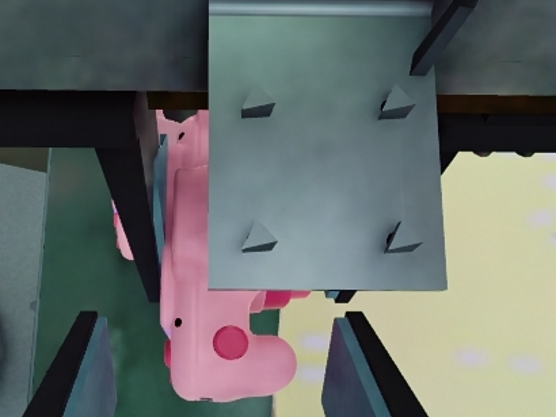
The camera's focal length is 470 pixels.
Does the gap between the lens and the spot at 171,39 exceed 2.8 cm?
Yep

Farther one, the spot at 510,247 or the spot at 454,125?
That's the spot at 510,247.

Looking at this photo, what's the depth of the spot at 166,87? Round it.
Looks like 7 cm.

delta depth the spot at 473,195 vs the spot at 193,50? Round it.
Something like 21 cm.

